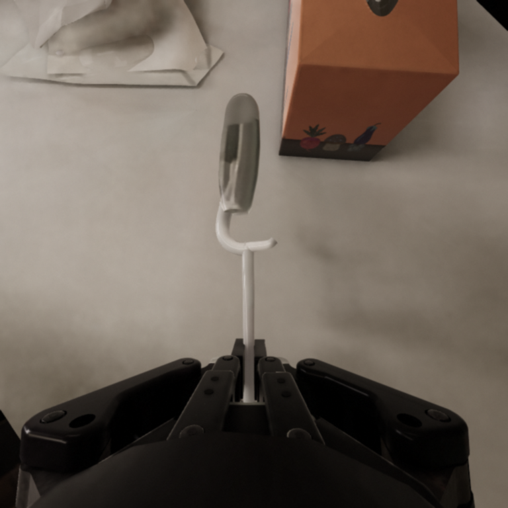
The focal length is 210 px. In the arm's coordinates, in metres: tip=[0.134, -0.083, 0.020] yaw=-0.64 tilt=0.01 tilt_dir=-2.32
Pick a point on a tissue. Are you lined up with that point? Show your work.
Tissue: pixel (118, 59)
Where the gripper would land: (251, 321)
Offset right in the image ≈ -0.176 m
Offset up in the image ≈ 0.334 m
Image right, in the arm's axes = (cos(yaw), sin(yaw)) = (cos(-0.64), sin(-0.64)) = (0.802, -0.597)
Image up, in the arm's axes = (-sin(yaw), cos(yaw)) = (0.597, 0.802)
Move = offset right · image right + offset up · image up = -0.176 · (0.802, -0.597) + 0.334 · (0.597, 0.802) = (0.058, 0.373) m
New position = tip + move = (0.134, -0.083) + (0.058, 0.373) = (0.192, 0.290) m
Length of the move = √(0.058² + 0.373²) = 0.377 m
Lined up (within 0.02 m)? 0.377 ≥ 0.02, so no
